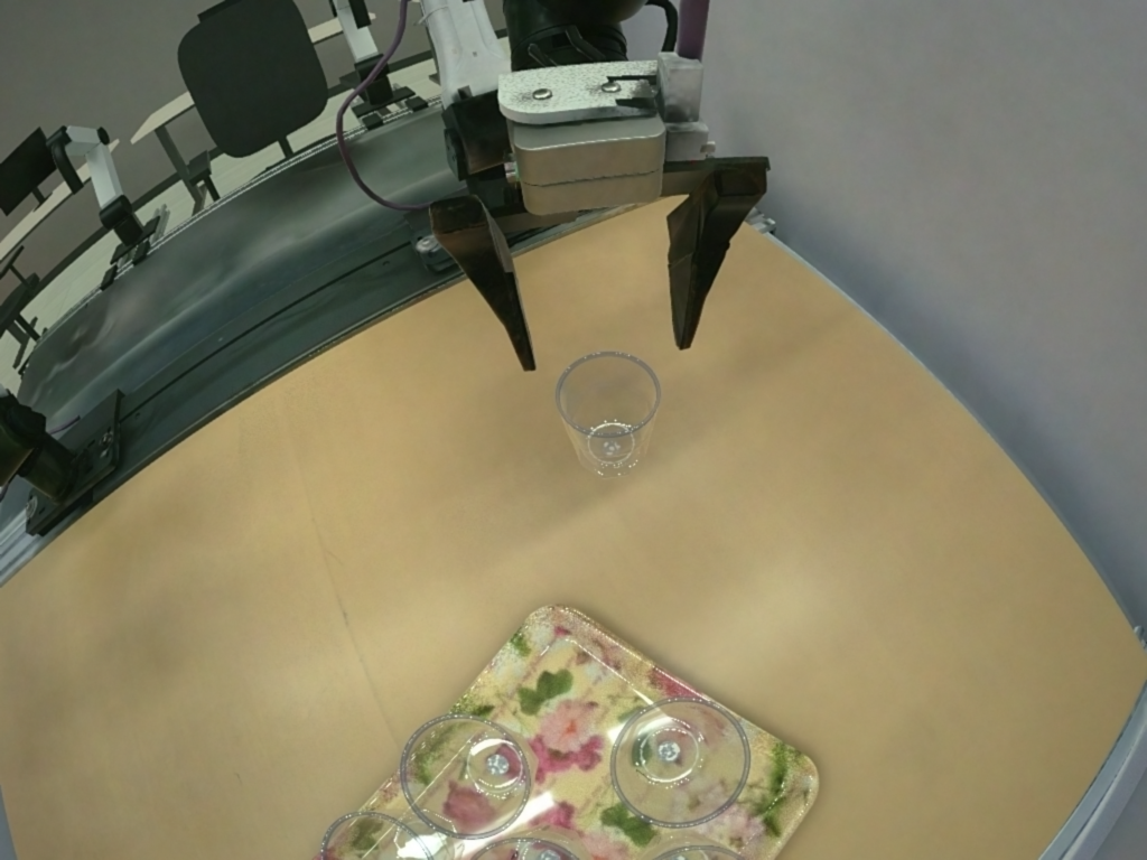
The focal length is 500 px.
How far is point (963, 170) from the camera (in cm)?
28.9
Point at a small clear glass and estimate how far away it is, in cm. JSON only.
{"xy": [621, 416], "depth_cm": 36.1}
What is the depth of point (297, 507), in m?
0.361
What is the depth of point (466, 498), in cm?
35.3
